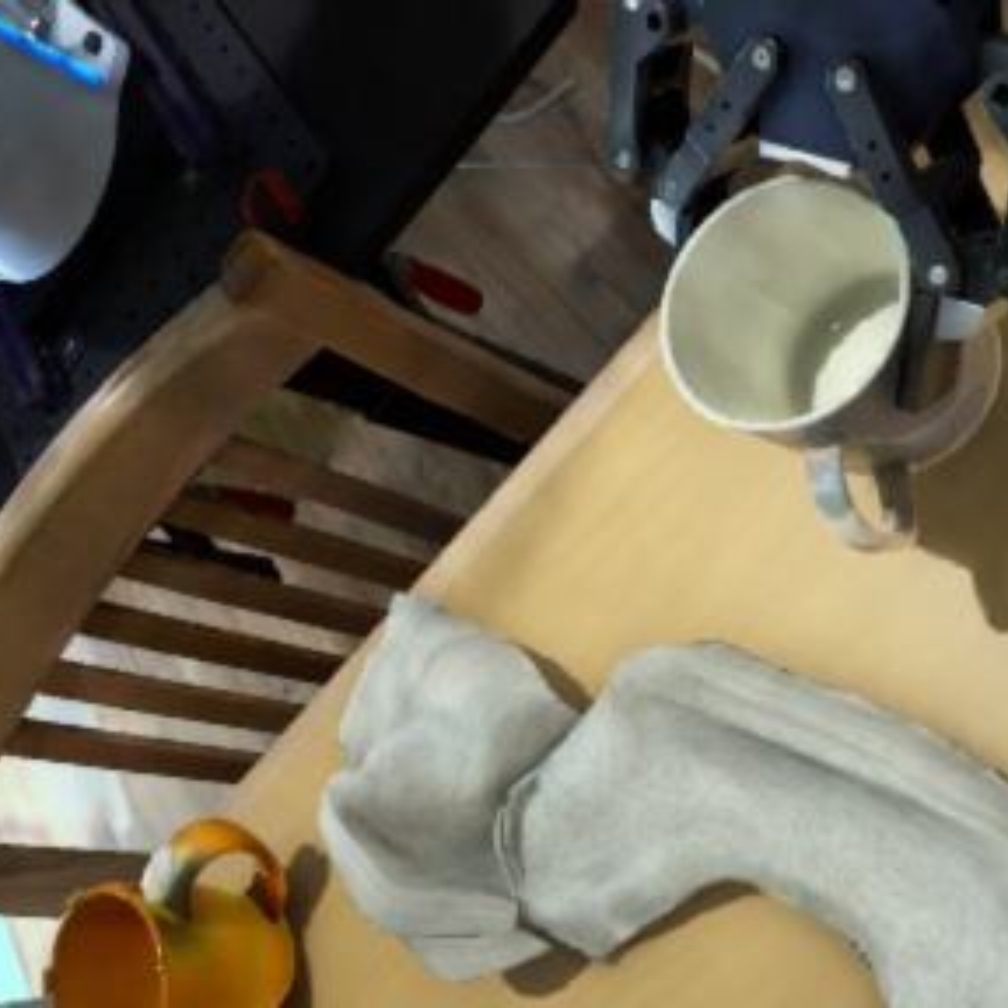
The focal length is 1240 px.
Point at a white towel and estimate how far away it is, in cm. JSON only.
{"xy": [428, 778], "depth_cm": 51.7}
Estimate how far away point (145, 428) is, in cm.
62.8
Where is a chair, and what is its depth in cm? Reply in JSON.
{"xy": [64, 572], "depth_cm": 67.6}
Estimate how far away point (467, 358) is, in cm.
66.1
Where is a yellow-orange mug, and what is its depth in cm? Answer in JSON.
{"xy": [117, 943], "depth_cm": 61.5}
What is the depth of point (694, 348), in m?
0.393
